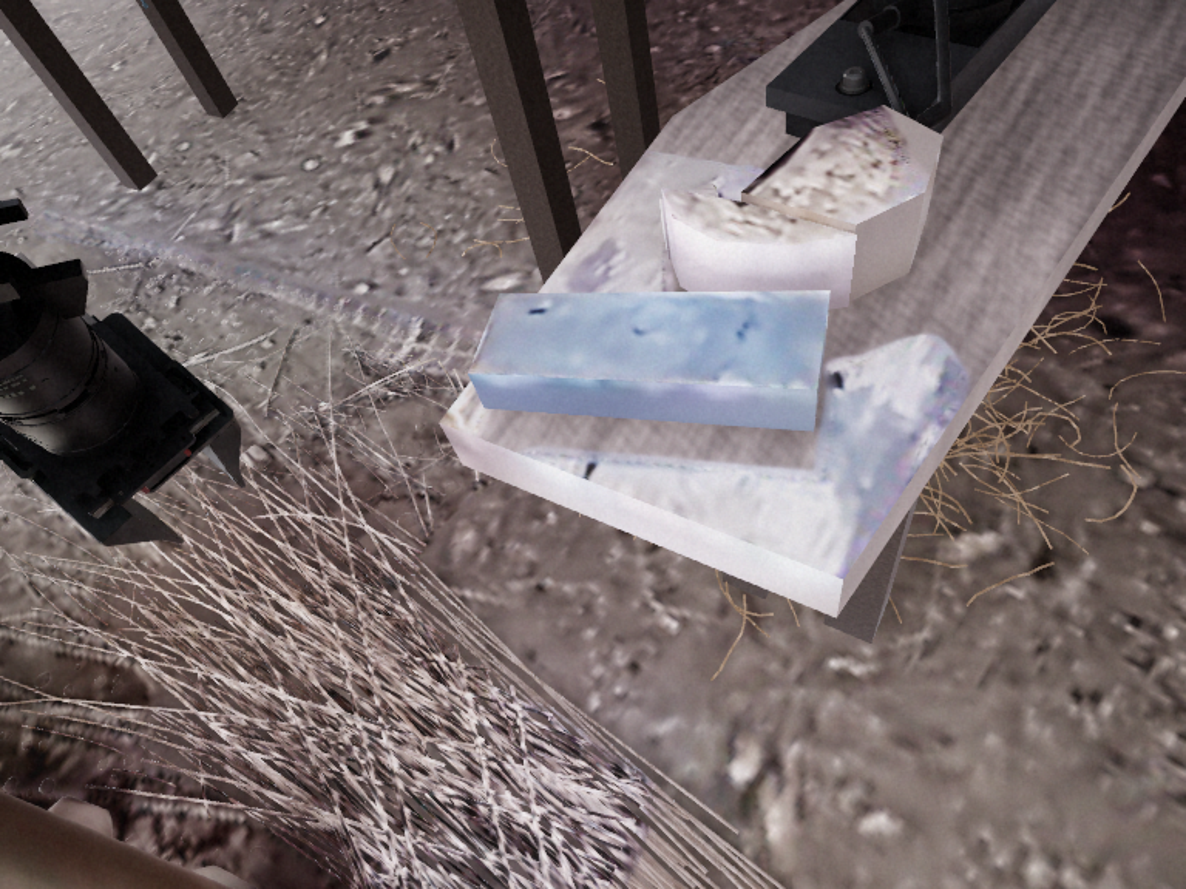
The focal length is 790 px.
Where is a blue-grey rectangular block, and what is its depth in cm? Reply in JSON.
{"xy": [714, 365], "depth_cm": 28.8}
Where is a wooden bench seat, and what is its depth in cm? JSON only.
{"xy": [975, 283], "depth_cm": 32.3}
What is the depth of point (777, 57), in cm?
44.1
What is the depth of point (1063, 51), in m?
0.40
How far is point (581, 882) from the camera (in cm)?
63.9
